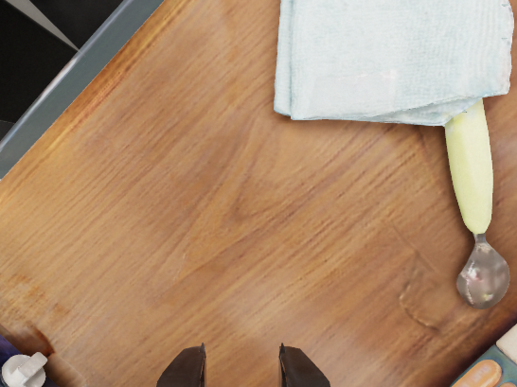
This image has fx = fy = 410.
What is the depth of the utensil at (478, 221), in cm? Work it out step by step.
Real size ~ 12.6 cm
Opposite edges: (469, 107), (485, 309)
Apparent size = sqrt((485 - 469)**2 + (309 - 107)**2) = 203 px
Distance from the camera = focal length * real size / apparent size = 410 * 12.6 / 203 = 25.4 cm
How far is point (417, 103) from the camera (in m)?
0.229
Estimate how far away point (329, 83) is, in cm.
23.8
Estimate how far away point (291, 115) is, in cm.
24.5
